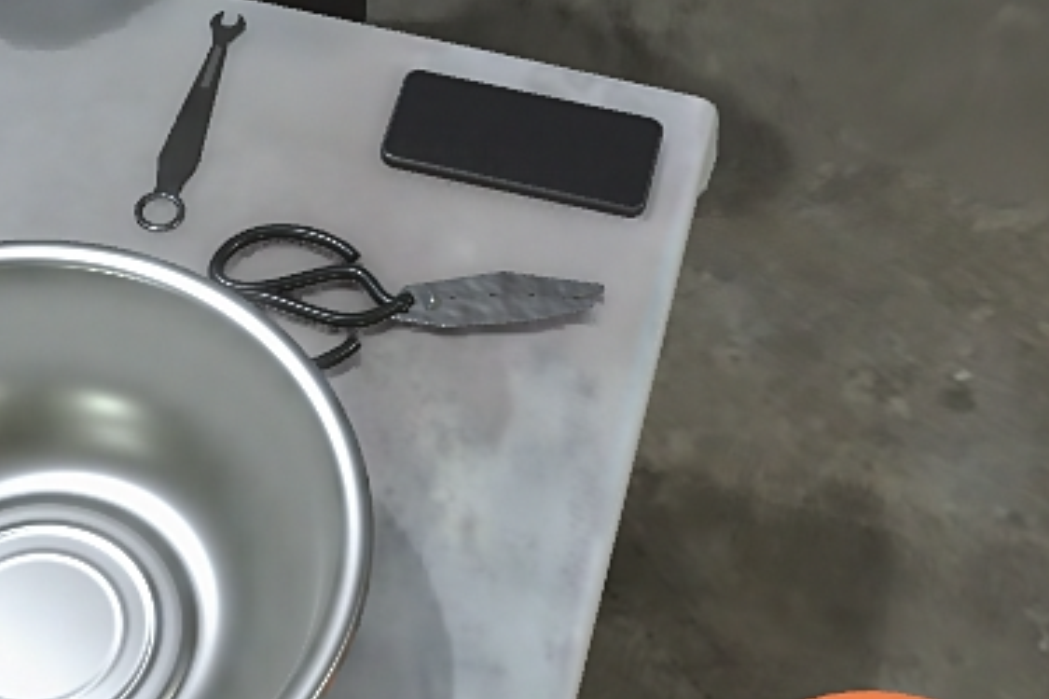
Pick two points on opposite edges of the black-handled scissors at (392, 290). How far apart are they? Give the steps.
Physical size ≈ 19.4 cm
Edges: (212, 255), (536, 319)
Size in pixels = √((536 − 212)² + (319 − 255)²) = 330 px
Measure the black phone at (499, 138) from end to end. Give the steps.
Physical size ≈ 16.5 cm
Edges: (391, 116), (654, 170)
Size in pixels = √((654 − 391)² + (170 − 116)²) = 268 px
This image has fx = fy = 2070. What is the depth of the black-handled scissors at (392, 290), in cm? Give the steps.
Distance from the camera = focal length × physical size ÷ size in pixels = 2070 × 19.4 ÷ 330 = 121.7 cm
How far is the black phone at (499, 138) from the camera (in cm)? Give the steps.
Distance from the camera = focal length × physical size ÷ size in pixels = 2070 × 16.5 ÷ 268 = 127.4 cm
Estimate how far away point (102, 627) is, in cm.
108.7
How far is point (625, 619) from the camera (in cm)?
163.7
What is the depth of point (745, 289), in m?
1.821
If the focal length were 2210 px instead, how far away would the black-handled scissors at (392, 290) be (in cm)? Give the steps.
Distance from the camera = focal length × physical size ÷ size in pixels = 2210 × 19.4 ÷ 330 = 129.9 cm
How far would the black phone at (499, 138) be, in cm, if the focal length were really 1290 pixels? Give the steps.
Distance from the camera = focal length × physical size ÷ size in pixels = 1290 × 16.5 ÷ 268 = 79.4 cm
